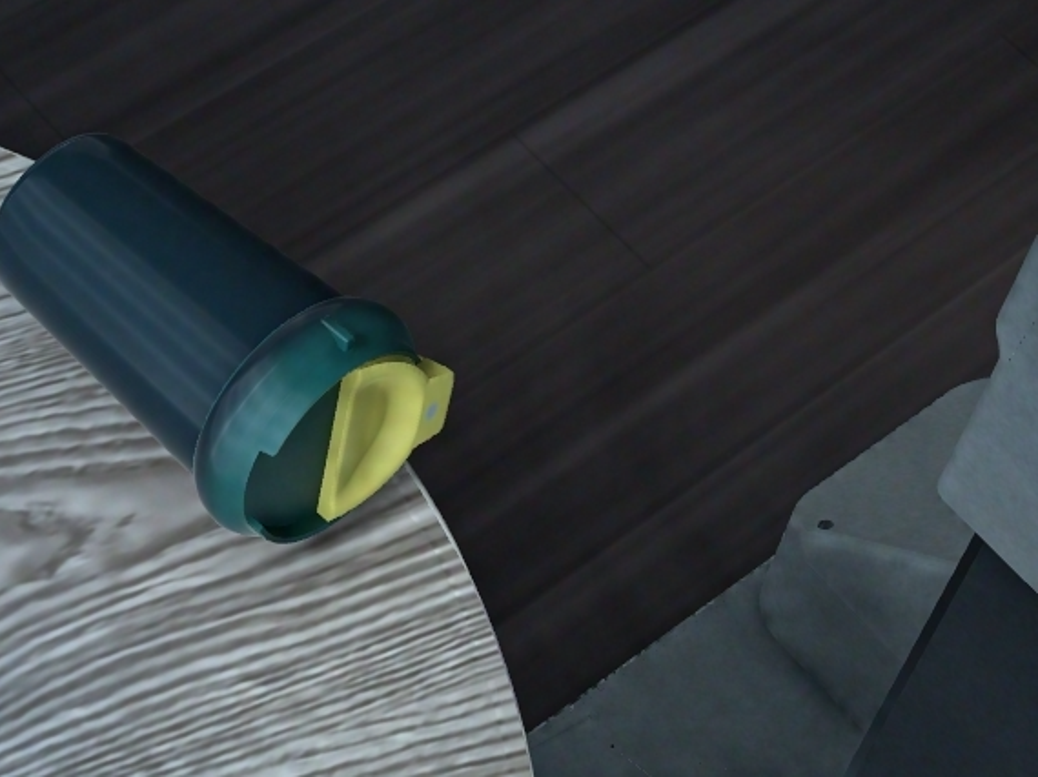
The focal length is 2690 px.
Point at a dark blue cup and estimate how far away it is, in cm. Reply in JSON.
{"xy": [332, 404], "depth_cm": 83.4}
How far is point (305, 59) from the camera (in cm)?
237.5
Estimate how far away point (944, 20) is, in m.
2.485
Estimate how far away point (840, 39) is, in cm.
245.8
